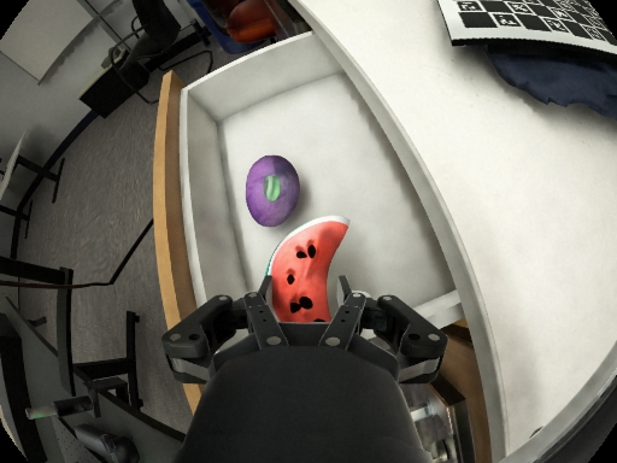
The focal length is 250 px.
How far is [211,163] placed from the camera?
1.077ft

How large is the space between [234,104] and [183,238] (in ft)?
0.845

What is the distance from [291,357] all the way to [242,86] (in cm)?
39.4

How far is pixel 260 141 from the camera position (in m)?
0.359

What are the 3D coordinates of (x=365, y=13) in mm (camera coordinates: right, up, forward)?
(59, 223, 183)

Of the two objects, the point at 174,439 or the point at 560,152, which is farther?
the point at 174,439

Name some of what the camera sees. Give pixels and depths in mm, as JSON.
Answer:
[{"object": "black chair", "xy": [148, 15], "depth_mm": 934}, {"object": "dark cylinder", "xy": [125, 443], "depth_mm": 190}, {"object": "purple plush eggplant", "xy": [278, 189], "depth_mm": 258}]

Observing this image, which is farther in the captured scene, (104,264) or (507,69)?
(104,264)

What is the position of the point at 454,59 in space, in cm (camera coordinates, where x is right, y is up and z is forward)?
(12.1, 14.2, 14.8)

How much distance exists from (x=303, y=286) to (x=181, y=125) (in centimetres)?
26.6

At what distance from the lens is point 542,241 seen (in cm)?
10.4

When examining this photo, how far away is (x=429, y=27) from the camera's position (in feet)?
0.535

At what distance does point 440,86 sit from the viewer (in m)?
0.144

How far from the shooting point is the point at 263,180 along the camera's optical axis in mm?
261

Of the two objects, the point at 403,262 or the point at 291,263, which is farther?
the point at 403,262

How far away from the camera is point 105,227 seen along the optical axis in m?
1.411

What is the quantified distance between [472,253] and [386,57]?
0.161 meters

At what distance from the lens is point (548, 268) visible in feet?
0.325
